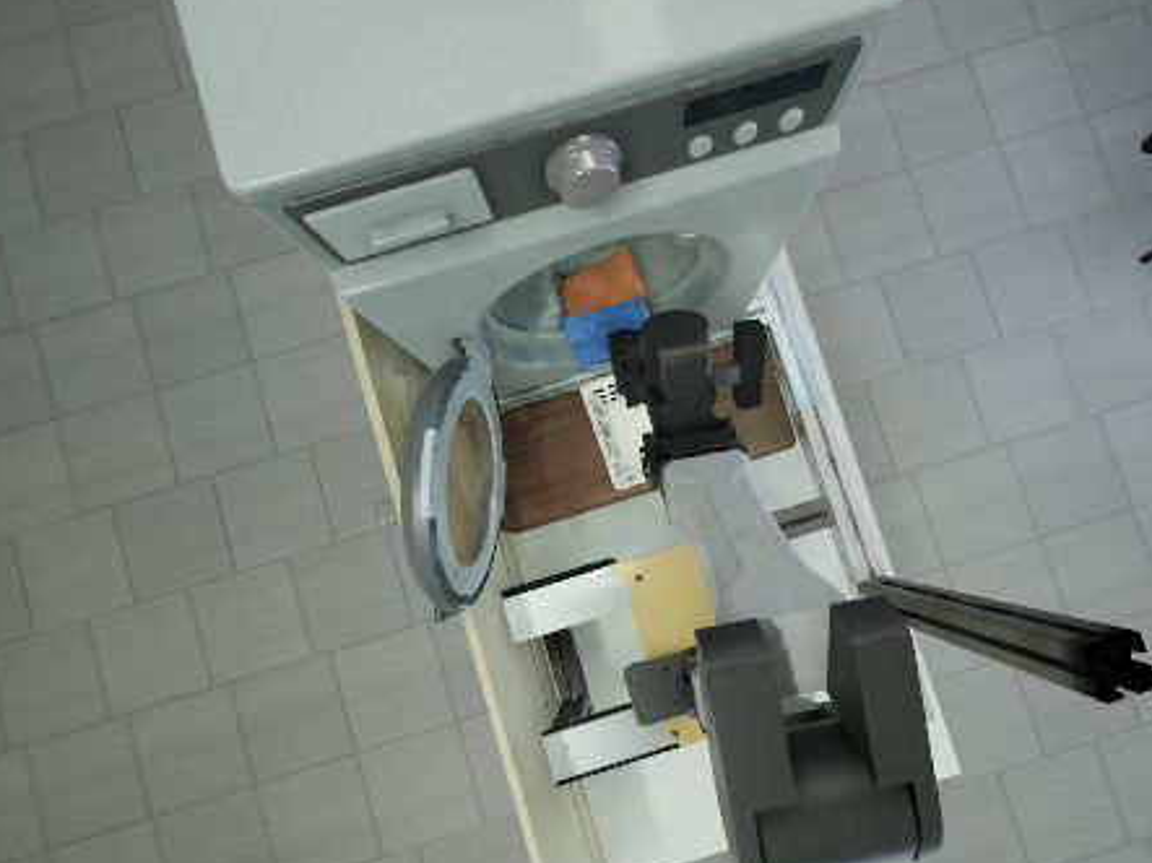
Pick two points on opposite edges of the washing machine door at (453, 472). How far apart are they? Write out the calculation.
Physical span ≈ 23.0 cm
Endpoints: (453, 358), (453, 616)
Apparent span = 616 - 358 = 258 px
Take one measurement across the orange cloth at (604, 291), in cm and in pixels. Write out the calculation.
Physical span ≈ 9.8 cm
Endpoints: (561, 308), (639, 279)
Apparent span = sqrt((639 - 561)^2 + (308 - 279)^2) = 83 px
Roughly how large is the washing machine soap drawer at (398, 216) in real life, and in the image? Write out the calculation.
Physical span ≈ 10.1 cm
Endpoints: (323, 239), (483, 192)
Apparent span = sqrt((483 - 323)^2 + (239 - 192)^2) = 167 px
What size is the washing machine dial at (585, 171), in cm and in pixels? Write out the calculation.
Physical span ≈ 4.4 cm
Endpoints: (546, 171), (618, 171)
Apparent span = 618 - 546 = 72 px
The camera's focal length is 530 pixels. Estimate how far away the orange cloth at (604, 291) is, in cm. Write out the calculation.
Distance from the camera = focal length * physical span / apparent span = 530 * 9.8 / 83 = 62.6 cm
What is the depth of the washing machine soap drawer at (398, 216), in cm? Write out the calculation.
Distance from the camera = focal length * physical span / apparent span = 530 * 10.1 / 167 = 32.1 cm
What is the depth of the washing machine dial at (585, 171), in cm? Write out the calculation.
Distance from the camera = focal length * physical span / apparent span = 530 * 4.4 / 72 = 32.4 cm
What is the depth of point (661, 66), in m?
0.282
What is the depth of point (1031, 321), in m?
1.660
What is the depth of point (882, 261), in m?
1.669
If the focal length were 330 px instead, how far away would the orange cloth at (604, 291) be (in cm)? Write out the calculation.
Distance from the camera = focal length * physical span / apparent span = 330 * 9.8 / 83 = 39.0 cm
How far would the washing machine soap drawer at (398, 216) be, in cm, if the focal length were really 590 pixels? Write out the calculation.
Distance from the camera = focal length * physical span / apparent span = 590 * 10.1 / 167 = 35.7 cm
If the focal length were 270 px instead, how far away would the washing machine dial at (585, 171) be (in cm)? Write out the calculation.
Distance from the camera = focal length * physical span / apparent span = 270 * 4.4 / 72 = 16.5 cm
